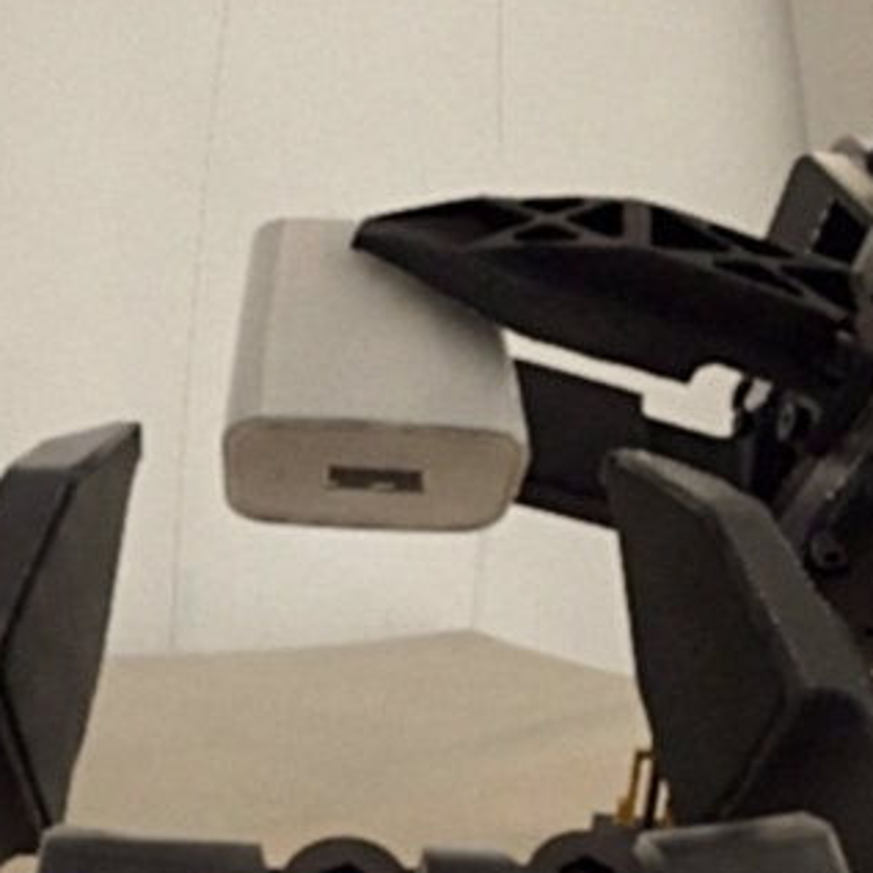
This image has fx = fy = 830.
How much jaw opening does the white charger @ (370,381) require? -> 3.7cm, roughly.
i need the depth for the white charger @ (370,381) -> I'd say 10.5cm.
